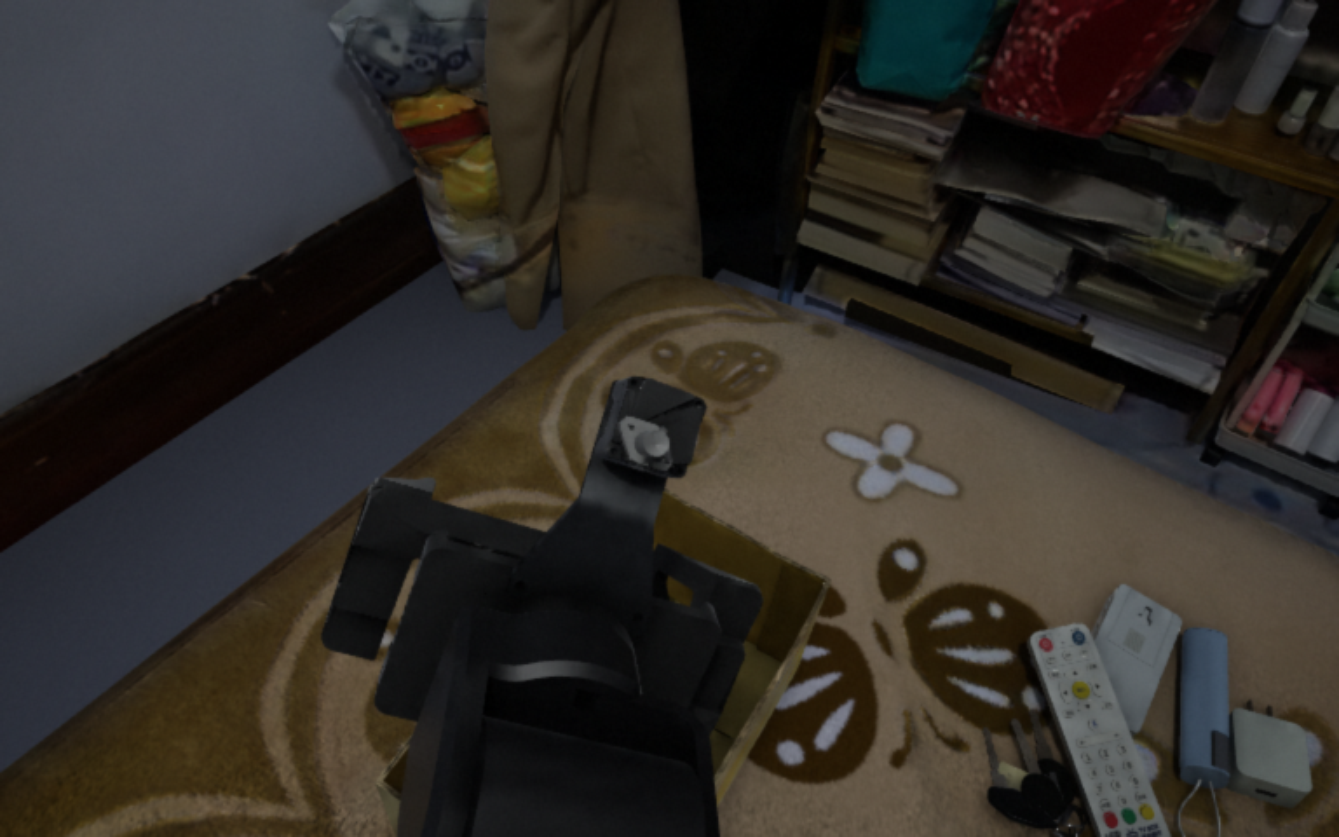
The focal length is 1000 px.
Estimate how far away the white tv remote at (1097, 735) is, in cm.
67.7
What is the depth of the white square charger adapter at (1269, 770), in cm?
66.3
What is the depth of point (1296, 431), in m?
1.392
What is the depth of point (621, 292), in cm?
100.7
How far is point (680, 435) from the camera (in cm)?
29.5
